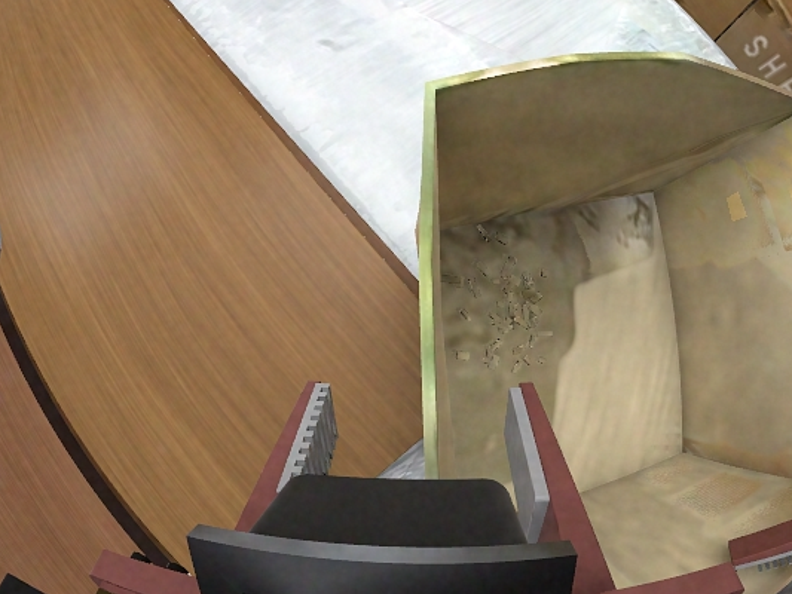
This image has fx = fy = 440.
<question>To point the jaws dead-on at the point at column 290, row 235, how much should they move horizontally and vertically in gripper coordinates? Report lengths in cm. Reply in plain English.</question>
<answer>The sideways and vertical offset from the gripper's axis to the point at column 290, row 235 is 10.9 centimeters left and 1.3 centimeters down.</answer>
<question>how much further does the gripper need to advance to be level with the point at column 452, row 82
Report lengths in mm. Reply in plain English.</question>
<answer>Along the gripper's pointing direction, the point at column 452, row 82 lies ahead of the fingertips by 50 millimeters.</answer>
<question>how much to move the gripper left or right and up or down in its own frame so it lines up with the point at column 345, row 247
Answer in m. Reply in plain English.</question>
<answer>In the gripper frame, pointing the fingers straight at the point at column 345, row 247 calls for a shift of 0.065 meters left and 0.024 meters down.</answer>
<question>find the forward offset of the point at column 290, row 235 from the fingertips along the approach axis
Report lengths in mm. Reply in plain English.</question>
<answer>Counting only the direction the gripper points, the point at column 290, row 235 is ahead of the jaw tips by 224 millimeters.</answer>
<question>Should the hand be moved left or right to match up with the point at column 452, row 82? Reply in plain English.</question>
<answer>To grasp the point at column 452, row 82, the jaws have to slide right.</answer>
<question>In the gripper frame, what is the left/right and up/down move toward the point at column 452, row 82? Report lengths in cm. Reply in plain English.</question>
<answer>Aligning the claw with the point at column 452, row 82 in gripper coordinates takes 1.0 centimeters right and 9.0 centimeters up.</answer>
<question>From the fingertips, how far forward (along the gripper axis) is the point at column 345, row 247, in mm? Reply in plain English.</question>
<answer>The axial distance from the jaws to the point at column 345, row 247 is 224 millimeters.</answer>
